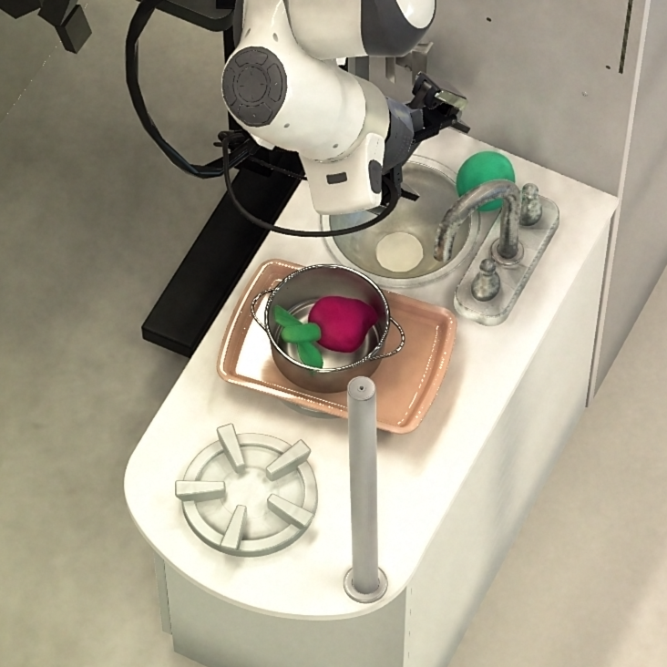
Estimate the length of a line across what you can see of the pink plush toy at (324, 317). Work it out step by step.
Real size ~ 5.7 cm
Edge pixels: (321, 296), (331, 351)
Size in the image = sqrt((331 - 321)**2 + (351 - 296)**2) = 56 px
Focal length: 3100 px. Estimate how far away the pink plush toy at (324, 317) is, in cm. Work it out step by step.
Depth = focal length * real size / size in the image = 3100 * 5.7 / 56 = 315.5 cm
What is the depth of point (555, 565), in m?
3.471
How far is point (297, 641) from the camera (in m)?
3.233
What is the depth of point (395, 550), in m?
2.984
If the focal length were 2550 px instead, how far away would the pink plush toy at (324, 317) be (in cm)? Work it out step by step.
Depth = focal length * real size / size in the image = 2550 * 5.7 / 56 = 259.6 cm
